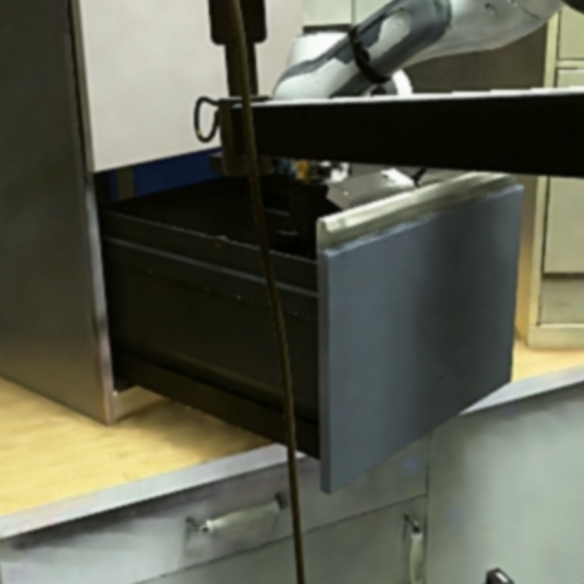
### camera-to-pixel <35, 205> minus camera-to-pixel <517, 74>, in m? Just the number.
-0.34

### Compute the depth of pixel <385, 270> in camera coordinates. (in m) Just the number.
1.02

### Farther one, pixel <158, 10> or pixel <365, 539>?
pixel <365, 539>

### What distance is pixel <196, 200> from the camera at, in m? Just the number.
1.39

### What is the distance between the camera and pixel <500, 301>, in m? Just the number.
1.22

